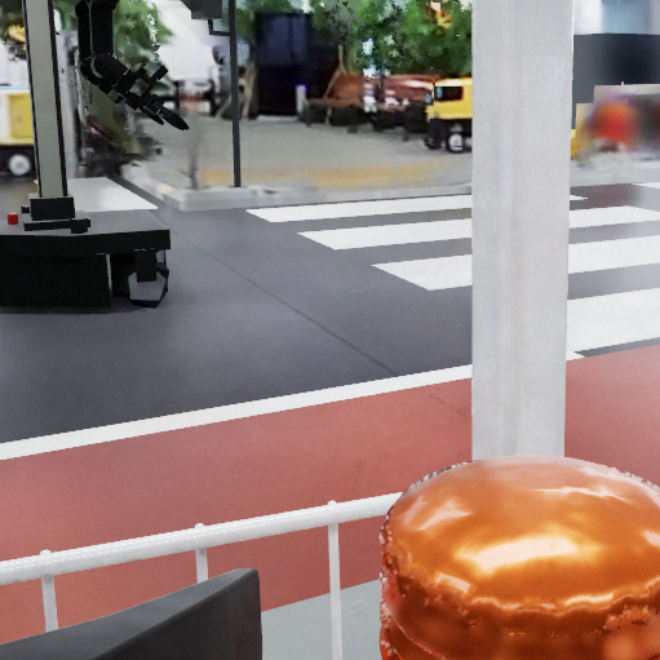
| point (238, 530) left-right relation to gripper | left |
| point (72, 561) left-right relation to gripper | left |
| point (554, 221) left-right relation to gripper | right |
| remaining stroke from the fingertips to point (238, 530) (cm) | 5 |
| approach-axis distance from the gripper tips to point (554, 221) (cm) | 7 |
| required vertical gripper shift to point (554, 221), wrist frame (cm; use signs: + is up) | +4 |
